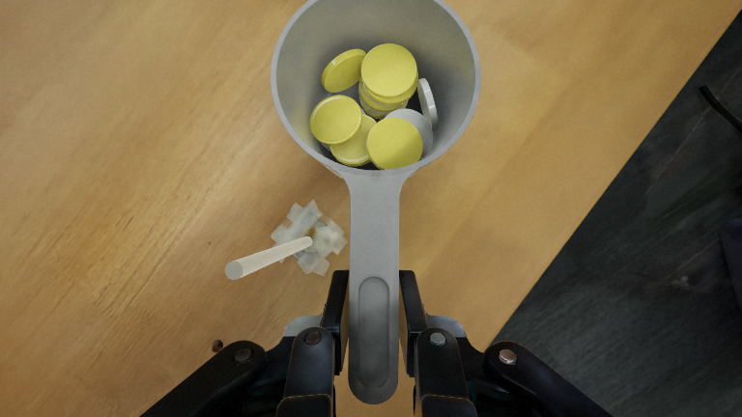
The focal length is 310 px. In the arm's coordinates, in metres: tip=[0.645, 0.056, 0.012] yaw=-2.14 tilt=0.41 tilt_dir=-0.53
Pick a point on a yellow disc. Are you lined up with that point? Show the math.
Yellow disc: pixel (391, 68)
Spot straight below the gripper: (374, 263)
Gap right in the image: about 0.010 m
Gap up in the image: about 0.109 m
Image right, in the arm's axes = (cos(yaw), sin(yaw)) = (cos(-2.14), sin(-2.14)) = (-0.539, -0.842)
Image up, in the arm's axes = (-sin(yaw), cos(yaw)) = (0.842, -0.539)
Move = gap right * image right + gap up * image up = 0.010 * (-0.539, -0.842) + 0.109 * (0.842, -0.539) = (0.086, -0.067) m
Goal = tip + move = (0.645, 0.056) + (0.086, -0.067) = (0.731, -0.011) m
Distance to move = sqrt(0.086^2 + (-0.067)^2) = 0.109 m
Lined up (within 0.02 m)? 0.109 >= 0.02, so no
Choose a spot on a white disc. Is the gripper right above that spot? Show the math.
White disc: pixel (431, 110)
Spot straight below the gripper: (374, 263)
Gap right in the image: about 0.030 m
Gap up in the image: about 0.085 m
Image right, in the arm's axes = (cos(yaw), sin(yaw)) = (cos(-2.14), sin(-2.14)) = (-0.539, -0.842)
Image up, in the arm's axes = (-sin(yaw), cos(yaw)) = (0.842, -0.539)
Move = gap right * image right + gap up * image up = 0.030 * (-0.539, -0.842) + 0.085 * (0.842, -0.539) = (0.055, -0.071) m
Goal = tip + move = (0.645, 0.056) + (0.055, -0.071) = (0.700, -0.015) m
Distance to move = sqrt(0.055^2 + (-0.071)^2) = 0.090 m
Lined up (within 0.02 m)? 0.090 >= 0.02, so no
